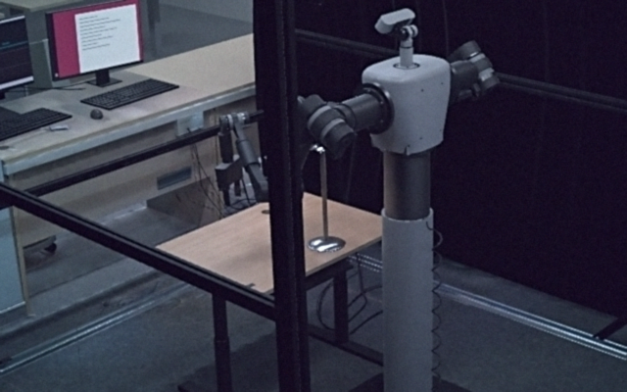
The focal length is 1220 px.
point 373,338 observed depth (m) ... 5.16
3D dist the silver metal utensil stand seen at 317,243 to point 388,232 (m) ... 0.40
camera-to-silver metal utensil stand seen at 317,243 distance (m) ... 4.56
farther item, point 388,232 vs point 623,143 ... point 623,143
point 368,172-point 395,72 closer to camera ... point 395,72
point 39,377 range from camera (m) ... 4.93
